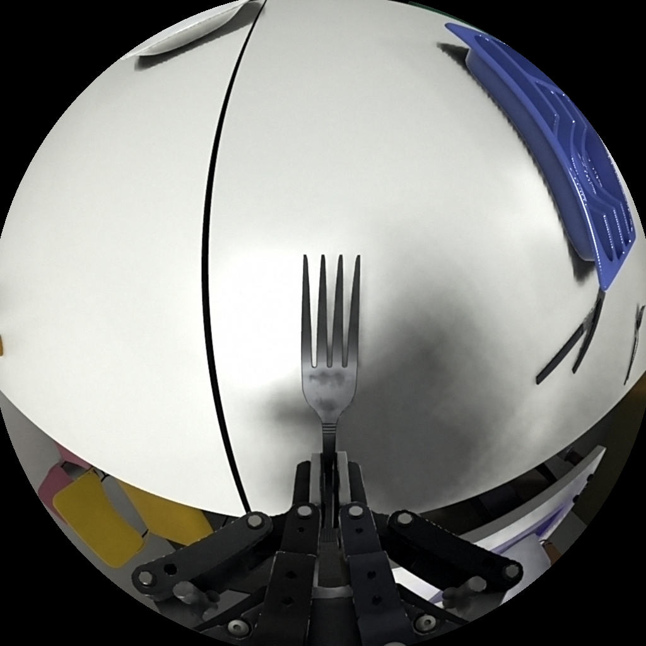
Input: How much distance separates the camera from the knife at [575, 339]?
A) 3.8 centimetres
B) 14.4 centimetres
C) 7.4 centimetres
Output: B
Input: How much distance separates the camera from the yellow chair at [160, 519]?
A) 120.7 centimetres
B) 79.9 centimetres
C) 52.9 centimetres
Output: C
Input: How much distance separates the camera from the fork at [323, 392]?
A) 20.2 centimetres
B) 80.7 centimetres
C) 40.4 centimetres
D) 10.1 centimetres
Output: D
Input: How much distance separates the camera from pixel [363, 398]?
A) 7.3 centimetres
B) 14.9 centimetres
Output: B
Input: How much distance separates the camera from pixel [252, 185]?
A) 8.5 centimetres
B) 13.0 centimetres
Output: B
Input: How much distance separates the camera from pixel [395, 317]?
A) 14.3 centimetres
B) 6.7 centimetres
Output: A
